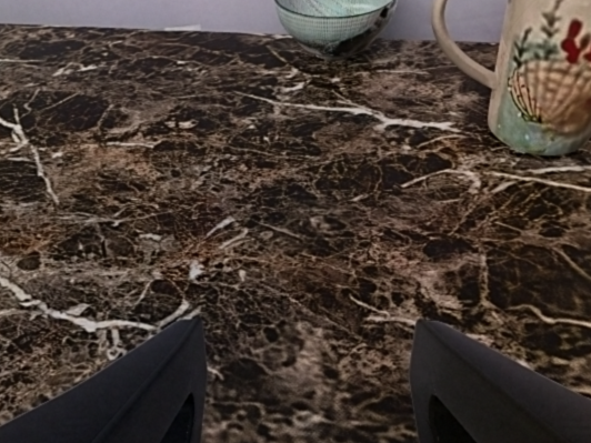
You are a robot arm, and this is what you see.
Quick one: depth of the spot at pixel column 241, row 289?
32.5 cm.

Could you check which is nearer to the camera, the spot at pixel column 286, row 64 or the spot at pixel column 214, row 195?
The spot at pixel column 214, row 195.

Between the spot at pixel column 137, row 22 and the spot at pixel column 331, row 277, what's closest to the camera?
The spot at pixel column 331, row 277.

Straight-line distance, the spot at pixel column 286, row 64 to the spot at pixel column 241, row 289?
27.2 cm.

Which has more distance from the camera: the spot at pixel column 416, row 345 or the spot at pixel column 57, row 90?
The spot at pixel column 57, row 90.

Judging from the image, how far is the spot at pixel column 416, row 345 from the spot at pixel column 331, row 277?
22.7 cm.

